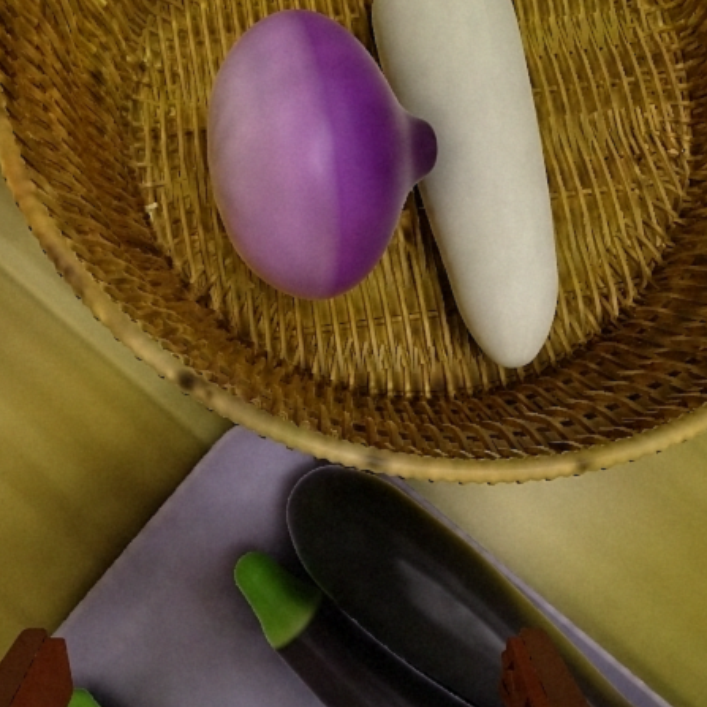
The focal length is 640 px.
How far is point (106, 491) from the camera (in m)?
0.23
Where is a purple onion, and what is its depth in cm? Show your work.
Pixel: (282, 179)
Opposite edges: (219, 69), (390, 240)
Size in pixels = √((390 - 219)² + (240 - 69)²) = 242 px
True size ≈ 6.2 cm
Distance from the camera = focal length · true size / size in pixels = 640 · 6.2 / 242 = 16.4 cm
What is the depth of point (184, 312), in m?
0.20
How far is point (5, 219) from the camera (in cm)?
24.1
